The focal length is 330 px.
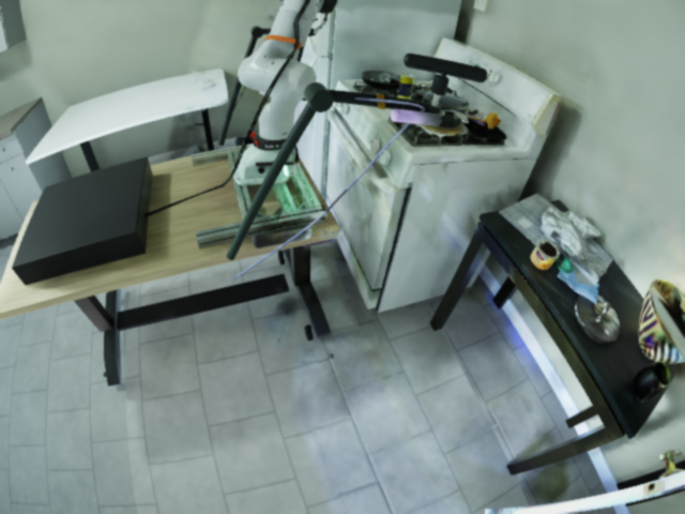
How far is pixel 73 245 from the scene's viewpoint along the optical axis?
739mm

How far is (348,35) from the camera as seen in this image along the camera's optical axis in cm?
130.8

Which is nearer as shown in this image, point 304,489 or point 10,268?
point 10,268

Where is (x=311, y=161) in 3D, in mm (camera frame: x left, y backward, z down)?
(174, -1829, -548)

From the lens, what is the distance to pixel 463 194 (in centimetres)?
118.6

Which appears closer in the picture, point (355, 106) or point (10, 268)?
point (10, 268)

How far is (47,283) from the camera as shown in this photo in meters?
0.74

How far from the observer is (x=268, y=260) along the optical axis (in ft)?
6.06

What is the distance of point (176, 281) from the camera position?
1.69 m

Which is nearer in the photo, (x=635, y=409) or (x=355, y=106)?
(x=635, y=409)

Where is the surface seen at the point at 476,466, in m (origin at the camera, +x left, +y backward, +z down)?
(-0.582, -1.149, 0.907)

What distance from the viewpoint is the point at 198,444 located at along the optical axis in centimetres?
113.8

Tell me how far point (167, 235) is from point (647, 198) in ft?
5.43

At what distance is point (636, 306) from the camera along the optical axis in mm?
854

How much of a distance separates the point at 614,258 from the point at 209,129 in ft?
8.39

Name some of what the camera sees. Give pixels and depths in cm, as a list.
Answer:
- blue cloth (589, 289): 87.4 cm
- dark mug (652, 387): 56.3 cm
- grey placemat (524, 210): 113.2 cm
- round lid (593, 324): 77.1 cm
- crumpled checked dish towel (561, 225): 102.6 cm

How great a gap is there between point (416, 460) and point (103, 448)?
1390 millimetres

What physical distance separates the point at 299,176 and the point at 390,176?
1.035 ft
